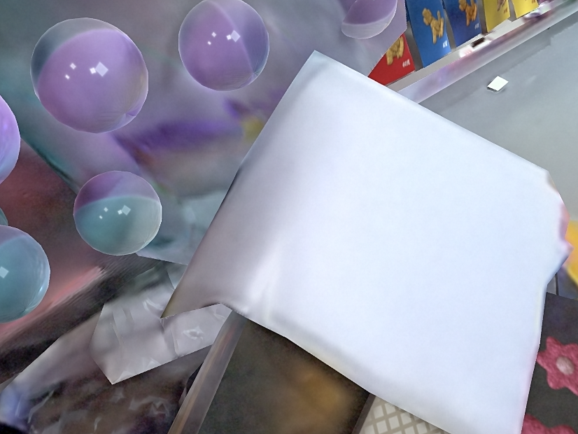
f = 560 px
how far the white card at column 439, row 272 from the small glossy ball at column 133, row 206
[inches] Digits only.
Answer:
8.3
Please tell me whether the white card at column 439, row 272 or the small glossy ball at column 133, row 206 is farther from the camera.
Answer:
small glossy ball
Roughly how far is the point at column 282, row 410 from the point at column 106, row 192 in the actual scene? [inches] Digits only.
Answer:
8.2
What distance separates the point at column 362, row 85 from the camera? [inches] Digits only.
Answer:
15.8
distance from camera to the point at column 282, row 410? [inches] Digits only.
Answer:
10.0
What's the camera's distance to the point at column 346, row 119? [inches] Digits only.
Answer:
14.9
